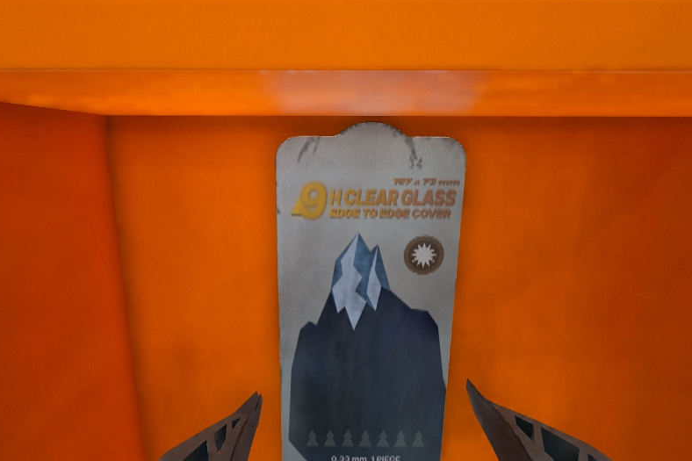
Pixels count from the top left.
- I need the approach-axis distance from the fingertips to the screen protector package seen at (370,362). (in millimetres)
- 23mm
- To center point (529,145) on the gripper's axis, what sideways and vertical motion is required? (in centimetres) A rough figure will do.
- right: 6cm, up: 9cm
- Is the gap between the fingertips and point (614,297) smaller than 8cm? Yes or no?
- no
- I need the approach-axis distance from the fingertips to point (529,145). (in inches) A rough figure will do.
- 1in
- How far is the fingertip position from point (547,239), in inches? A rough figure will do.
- 4in
